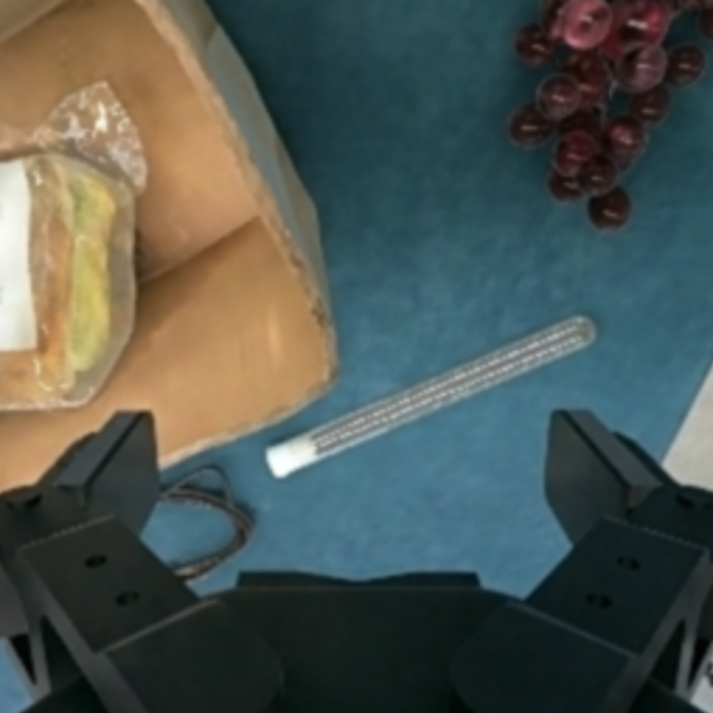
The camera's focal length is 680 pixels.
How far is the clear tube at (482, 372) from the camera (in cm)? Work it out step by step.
True size ≈ 19.0 cm
Opposite edges: (292, 454), (595, 324)
Size in the image = √((595 − 292)² + (454 − 324)²) = 330 px
Depth = focal length × true size / size in the image = 680 × 19.0 / 330 = 39.2 cm
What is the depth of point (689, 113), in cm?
33.4
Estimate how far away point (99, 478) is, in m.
0.113
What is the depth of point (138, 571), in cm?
7.7
